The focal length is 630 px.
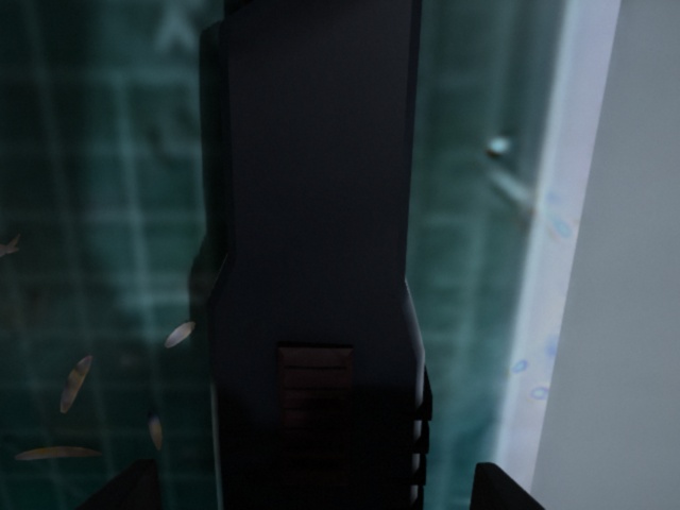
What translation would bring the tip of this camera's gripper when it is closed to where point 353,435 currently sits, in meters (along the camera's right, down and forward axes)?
(0.006, -0.008, 0.003)

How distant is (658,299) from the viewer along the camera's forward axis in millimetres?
125

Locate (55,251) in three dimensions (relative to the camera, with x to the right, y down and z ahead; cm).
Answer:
(-5.3, -0.1, 11.8)

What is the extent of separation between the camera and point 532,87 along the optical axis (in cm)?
10.5

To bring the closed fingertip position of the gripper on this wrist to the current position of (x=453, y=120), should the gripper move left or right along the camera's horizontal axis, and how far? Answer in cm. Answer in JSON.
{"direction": "right", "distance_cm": 2.3}

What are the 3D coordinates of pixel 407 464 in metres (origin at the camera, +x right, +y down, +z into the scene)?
(0.012, 0.037, 0.111)

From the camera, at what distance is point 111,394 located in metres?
0.132

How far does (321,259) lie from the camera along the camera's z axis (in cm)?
9.8

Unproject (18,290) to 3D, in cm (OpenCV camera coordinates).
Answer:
(-6.1, 0.7, 12.1)

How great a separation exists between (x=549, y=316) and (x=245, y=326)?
0.061 metres

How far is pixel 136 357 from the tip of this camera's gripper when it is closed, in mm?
47

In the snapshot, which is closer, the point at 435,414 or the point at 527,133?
the point at 527,133

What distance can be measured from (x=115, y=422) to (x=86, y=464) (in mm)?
14

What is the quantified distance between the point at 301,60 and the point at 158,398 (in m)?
0.079

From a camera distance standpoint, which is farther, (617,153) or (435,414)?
(435,414)

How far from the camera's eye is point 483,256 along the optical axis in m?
0.118

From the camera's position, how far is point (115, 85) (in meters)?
0.105

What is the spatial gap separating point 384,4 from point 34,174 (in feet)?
0.224

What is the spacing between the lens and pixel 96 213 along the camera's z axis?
115 mm

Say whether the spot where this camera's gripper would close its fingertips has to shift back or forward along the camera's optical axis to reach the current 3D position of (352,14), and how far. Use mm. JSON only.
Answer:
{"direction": "back", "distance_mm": 20}

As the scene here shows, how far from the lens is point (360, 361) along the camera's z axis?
0.103 metres

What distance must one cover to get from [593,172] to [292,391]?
0.066 metres

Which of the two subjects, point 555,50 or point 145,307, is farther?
point 145,307

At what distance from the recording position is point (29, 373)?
129 millimetres

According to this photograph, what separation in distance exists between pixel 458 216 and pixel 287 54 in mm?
45
